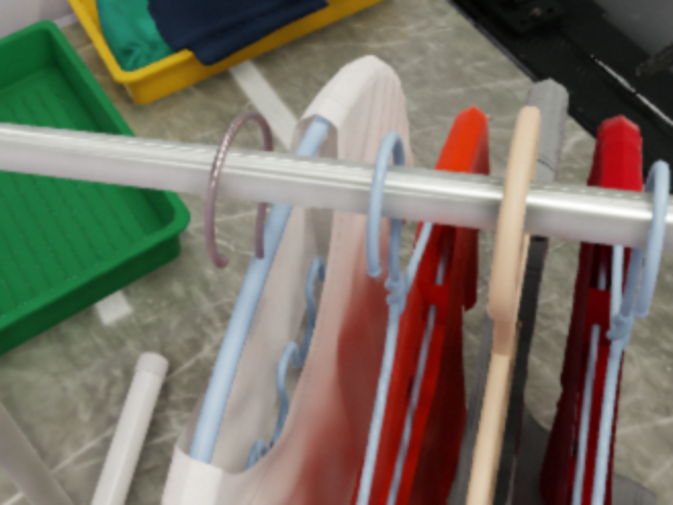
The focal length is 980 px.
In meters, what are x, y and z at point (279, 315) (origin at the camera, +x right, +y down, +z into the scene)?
(-0.027, 0.029, 0.461)

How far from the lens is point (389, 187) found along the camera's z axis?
1.008ft

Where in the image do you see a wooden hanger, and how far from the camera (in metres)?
(477, 497), 0.353 metres

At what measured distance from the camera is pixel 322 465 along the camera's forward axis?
1.830 ft

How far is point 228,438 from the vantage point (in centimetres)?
41.7

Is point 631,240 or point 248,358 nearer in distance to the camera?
point 631,240

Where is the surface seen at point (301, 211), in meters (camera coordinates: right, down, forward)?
(-0.017, -0.020, 0.469)

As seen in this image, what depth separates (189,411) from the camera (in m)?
0.880

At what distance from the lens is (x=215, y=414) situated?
35.1cm

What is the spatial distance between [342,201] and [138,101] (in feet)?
2.717

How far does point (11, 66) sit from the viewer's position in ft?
3.664

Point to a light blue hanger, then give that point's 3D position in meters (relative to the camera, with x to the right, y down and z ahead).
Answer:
(246, 311), at (-0.034, 0.022, 0.368)

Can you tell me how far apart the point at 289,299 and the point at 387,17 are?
2.464 feet

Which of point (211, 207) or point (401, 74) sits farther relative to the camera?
point (401, 74)

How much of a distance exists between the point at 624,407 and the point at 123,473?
42.0 cm

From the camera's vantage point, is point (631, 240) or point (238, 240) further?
point (238, 240)

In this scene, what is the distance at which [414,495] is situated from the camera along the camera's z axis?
1.560ft

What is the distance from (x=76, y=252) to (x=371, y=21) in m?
0.445

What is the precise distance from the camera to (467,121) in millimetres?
536
